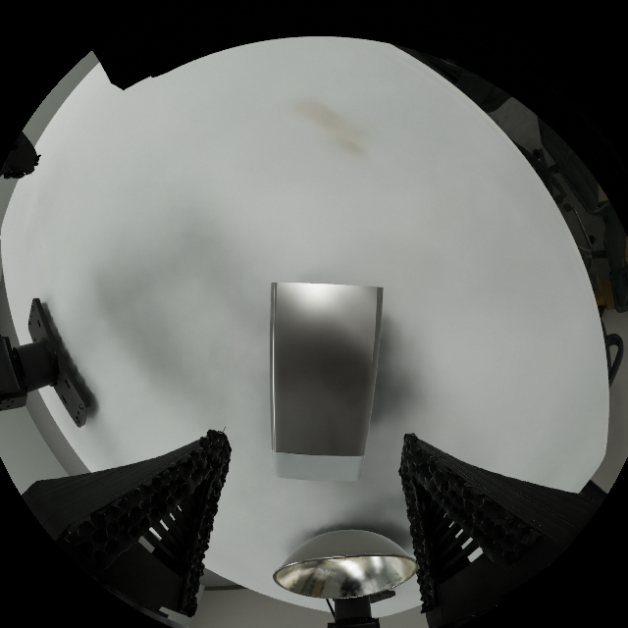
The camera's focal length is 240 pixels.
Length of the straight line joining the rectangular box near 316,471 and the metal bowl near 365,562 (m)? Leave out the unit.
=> 0.272
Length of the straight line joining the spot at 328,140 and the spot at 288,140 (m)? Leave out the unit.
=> 0.034
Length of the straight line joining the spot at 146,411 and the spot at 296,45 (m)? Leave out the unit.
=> 0.456
